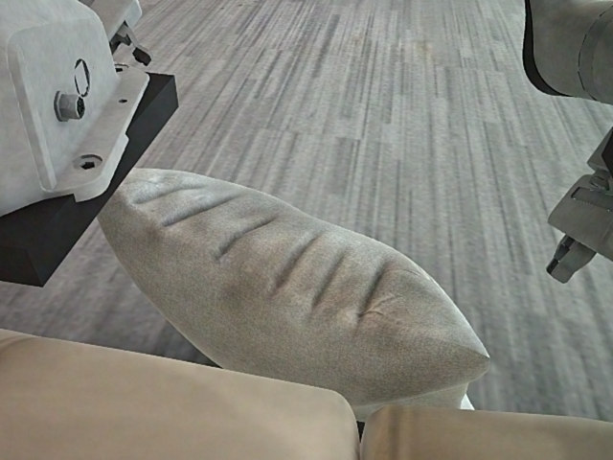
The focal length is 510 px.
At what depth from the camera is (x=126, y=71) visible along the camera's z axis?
39.5 cm

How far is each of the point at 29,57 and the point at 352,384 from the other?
0.29 meters

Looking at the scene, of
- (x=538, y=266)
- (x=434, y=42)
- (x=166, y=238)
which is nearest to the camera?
(x=166, y=238)

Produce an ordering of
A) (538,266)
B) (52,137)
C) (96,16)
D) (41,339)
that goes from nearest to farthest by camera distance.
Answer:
(52,137)
(41,339)
(96,16)
(538,266)

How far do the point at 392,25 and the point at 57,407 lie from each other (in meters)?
1.80

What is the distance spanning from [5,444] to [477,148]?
114.4cm

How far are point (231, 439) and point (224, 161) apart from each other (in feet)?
2.99

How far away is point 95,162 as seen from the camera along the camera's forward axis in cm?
30.3

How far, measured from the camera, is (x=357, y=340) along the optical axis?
363mm

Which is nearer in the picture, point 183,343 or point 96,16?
point 96,16

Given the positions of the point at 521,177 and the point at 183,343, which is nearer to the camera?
the point at 183,343

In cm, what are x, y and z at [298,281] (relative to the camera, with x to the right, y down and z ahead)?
(-0.7, 4.1, 41.0)

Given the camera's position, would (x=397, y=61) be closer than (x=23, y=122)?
No

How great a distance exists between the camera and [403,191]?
1060 mm

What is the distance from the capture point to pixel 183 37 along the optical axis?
64.76 inches

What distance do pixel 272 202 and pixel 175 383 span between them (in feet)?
0.81

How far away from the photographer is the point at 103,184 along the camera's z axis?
293 mm

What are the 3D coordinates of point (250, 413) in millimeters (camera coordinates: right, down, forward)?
(-29, 96, 269)

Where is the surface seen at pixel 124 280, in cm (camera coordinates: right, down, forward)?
(-29.8, 8.3, 84.2)

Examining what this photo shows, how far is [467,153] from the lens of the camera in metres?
1.18

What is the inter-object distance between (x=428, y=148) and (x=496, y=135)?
0.629 feet

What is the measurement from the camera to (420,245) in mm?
934

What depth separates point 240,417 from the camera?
266mm
